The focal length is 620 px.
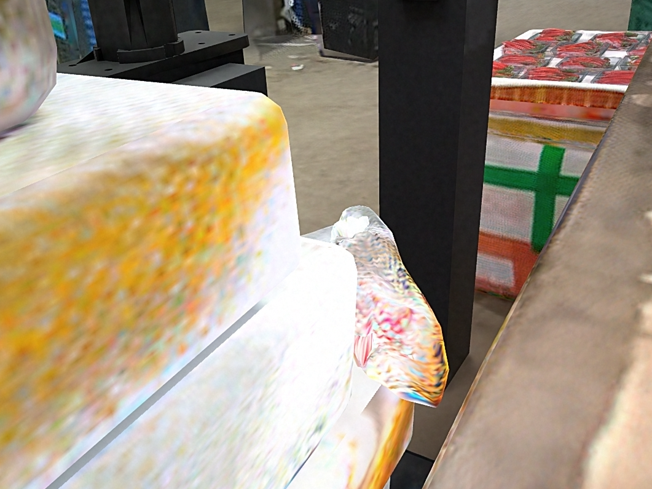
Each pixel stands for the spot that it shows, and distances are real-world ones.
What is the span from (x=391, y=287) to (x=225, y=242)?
10.0cm

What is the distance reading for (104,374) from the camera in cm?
8.9

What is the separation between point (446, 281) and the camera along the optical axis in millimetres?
1099

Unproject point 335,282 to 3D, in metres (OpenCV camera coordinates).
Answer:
(0.002, 0.009, 0.145)

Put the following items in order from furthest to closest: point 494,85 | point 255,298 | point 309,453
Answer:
point 494,85 > point 309,453 > point 255,298

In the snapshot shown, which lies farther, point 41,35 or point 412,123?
point 412,123

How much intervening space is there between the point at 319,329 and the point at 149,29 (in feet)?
1.281

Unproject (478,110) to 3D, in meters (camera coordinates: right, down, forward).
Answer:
(0.250, -0.219, 1.021)

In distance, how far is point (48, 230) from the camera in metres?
0.077

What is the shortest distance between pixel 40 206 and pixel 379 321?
4.78 inches

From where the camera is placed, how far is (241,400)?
118 millimetres

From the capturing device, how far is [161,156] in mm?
94

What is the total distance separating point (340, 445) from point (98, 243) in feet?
0.338

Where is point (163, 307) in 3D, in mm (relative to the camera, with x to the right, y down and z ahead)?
(-26, 10, 97)

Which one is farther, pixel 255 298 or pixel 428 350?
pixel 428 350

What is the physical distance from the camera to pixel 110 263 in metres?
0.086

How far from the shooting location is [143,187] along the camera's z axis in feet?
0.293

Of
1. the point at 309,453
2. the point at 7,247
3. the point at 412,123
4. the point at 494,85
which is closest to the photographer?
the point at 7,247

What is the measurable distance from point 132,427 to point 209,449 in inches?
0.67

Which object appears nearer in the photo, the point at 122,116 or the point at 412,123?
the point at 122,116

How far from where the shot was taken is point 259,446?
0.130 meters

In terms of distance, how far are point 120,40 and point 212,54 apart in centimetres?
8.1

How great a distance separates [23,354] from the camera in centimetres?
7.6
